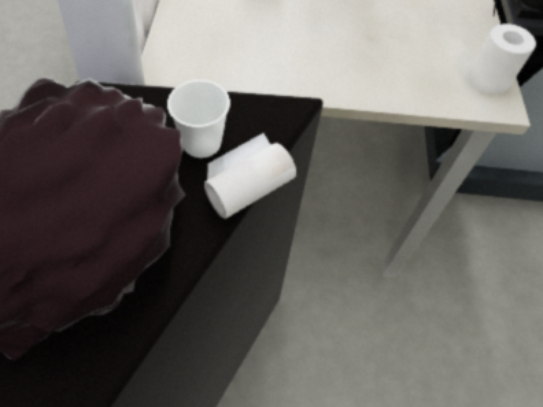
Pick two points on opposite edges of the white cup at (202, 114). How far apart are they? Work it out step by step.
Real size: about 10.0 cm
Opposite edges: (189, 80), (217, 150)
Size in the image = sqrt((217 - 189)^2 + (150 - 80)^2) = 75 px
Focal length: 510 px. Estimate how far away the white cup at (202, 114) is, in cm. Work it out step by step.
Distance = focal length * real size / size in the image = 510 * 10.0 / 75 = 68.0 cm
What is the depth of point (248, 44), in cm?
95.7
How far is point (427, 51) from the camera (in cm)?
95.3
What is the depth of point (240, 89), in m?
0.888
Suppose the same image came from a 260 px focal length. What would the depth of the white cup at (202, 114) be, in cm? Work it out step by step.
Distance = focal length * real size / size in the image = 260 * 10.0 / 75 = 34.7 cm
